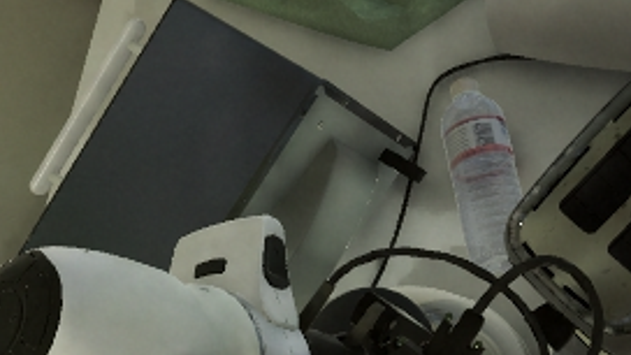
Give the depth of pixel x=353, y=209 relative to the camera. In centimeters, please.

92.8

How far does the camera sit from pixel x=291, y=207? In centimeters, please.

88.3

Please tell me whether pixel x=360, y=68 or pixel x=184, y=103 is farther from the camera.

pixel x=360, y=68

